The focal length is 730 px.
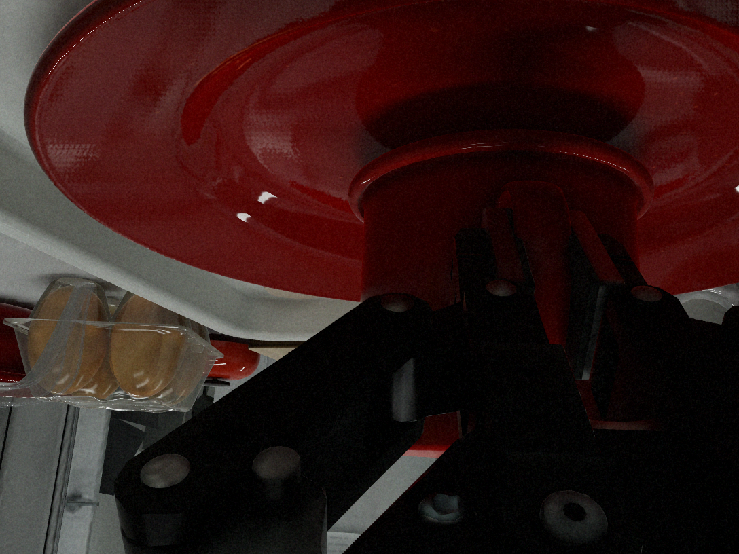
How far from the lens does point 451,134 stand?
187 millimetres

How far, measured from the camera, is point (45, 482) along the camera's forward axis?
163.4cm

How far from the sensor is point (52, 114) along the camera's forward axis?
176 millimetres

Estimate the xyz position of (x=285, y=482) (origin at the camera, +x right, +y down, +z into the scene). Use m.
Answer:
(-0.010, 0.025, 0.089)

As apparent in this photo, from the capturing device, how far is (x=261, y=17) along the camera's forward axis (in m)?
0.144

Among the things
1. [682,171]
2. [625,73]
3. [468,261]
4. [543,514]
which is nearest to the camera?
[543,514]

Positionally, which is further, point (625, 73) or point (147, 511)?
point (625, 73)

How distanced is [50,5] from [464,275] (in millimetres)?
117

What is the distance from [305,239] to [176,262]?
8.9cm

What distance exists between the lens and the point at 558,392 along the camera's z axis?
93 millimetres

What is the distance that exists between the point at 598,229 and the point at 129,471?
0.444 feet

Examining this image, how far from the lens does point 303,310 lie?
1.424ft

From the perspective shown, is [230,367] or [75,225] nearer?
[75,225]

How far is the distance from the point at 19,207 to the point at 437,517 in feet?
0.720

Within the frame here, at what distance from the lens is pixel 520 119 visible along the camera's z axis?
0.677 feet

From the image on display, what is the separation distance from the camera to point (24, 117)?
0.583 ft

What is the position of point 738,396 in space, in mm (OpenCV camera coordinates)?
(48, 15, 94)

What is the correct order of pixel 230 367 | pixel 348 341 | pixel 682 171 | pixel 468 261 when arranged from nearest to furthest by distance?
pixel 348 341
pixel 468 261
pixel 682 171
pixel 230 367

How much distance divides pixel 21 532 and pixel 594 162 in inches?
65.95

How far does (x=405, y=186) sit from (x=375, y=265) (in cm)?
2.3

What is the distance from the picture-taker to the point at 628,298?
4.96 inches

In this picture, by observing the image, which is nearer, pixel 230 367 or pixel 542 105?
pixel 542 105

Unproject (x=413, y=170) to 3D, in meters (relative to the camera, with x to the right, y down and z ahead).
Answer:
(0.012, -0.029, 0.196)
